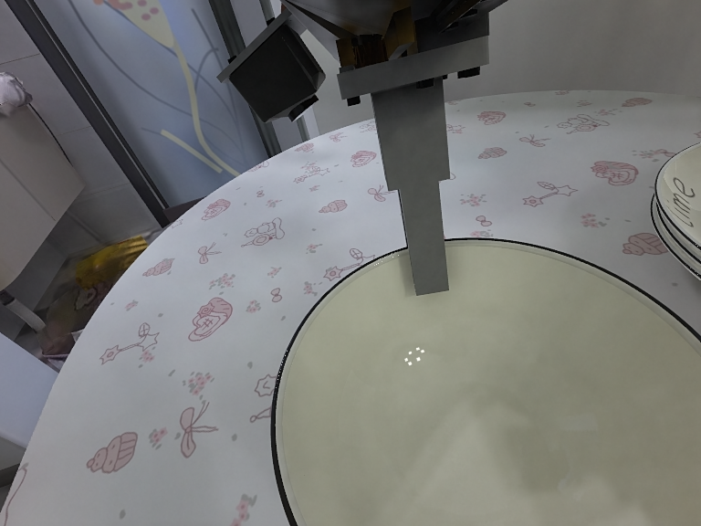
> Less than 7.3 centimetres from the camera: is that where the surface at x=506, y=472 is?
Nope
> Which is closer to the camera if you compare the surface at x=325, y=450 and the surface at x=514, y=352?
The surface at x=325, y=450
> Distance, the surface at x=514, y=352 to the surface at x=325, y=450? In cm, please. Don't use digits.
Nine centimetres
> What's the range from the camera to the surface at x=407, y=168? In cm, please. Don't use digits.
Eleven centimetres
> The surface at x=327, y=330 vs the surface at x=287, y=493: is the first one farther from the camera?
Yep
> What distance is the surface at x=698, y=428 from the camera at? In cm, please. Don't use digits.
Nine centimetres
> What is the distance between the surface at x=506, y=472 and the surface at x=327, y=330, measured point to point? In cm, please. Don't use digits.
Eight centimetres
